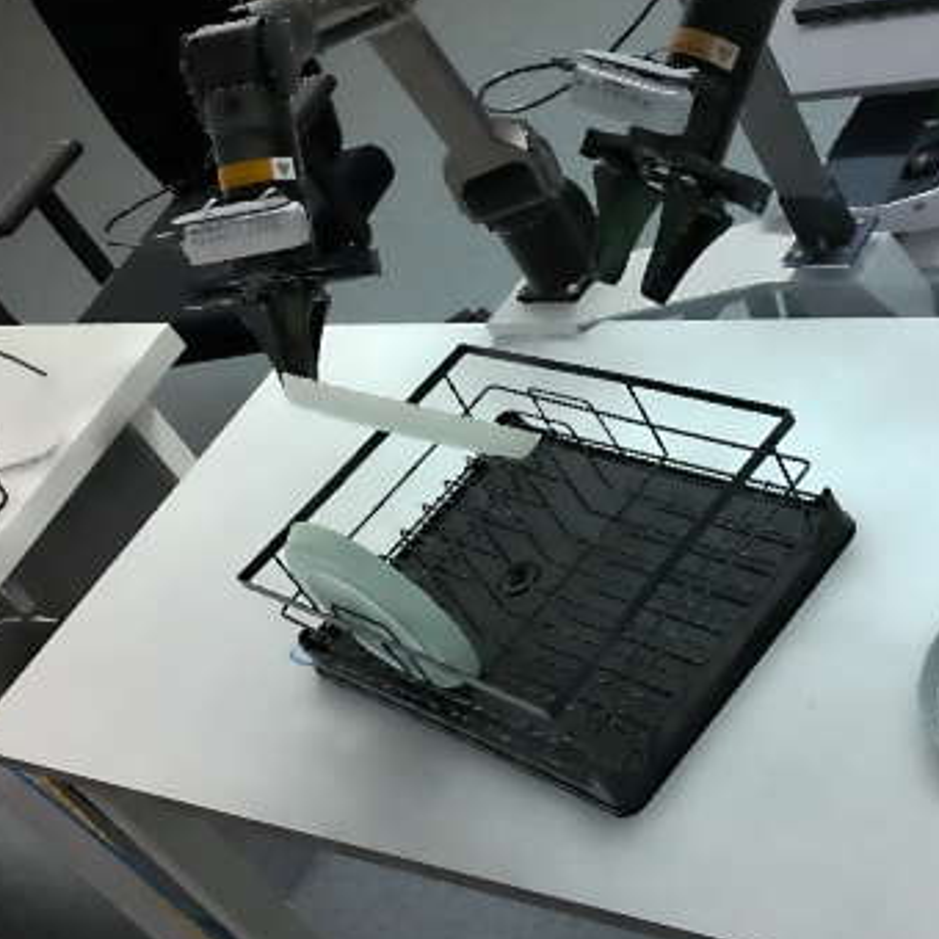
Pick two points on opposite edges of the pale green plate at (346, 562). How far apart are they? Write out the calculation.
Real size ≈ 17.1 cm
Opposite edges: (285, 544), (477, 659)
Size in pixels = √((477 - 285)² + (659 - 544)²) = 224 px
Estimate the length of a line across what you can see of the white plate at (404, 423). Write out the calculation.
Real size ≈ 17.2 cm
Opposite edges: (284, 390), (532, 449)
Size in pixels = √((532 - 284)² + (449 - 390)²) = 255 px
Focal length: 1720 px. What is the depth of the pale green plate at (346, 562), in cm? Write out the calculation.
Distance from the camera = focal length · real size / size in pixels = 1720 · 17.1 / 224 = 131.3 cm
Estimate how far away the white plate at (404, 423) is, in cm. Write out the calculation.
Distance from the camera = focal length · real size / size in pixels = 1720 · 17.2 / 255 = 116.0 cm
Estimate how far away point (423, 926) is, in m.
2.290
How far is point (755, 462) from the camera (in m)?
1.234
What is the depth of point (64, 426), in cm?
203.5
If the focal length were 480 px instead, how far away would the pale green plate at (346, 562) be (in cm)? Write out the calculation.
Distance from the camera = focal length · real size / size in pixels = 480 · 17.1 / 224 = 36.6 cm
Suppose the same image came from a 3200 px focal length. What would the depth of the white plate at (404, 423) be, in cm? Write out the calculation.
Distance from the camera = focal length · real size / size in pixels = 3200 · 17.2 / 255 = 215.8 cm
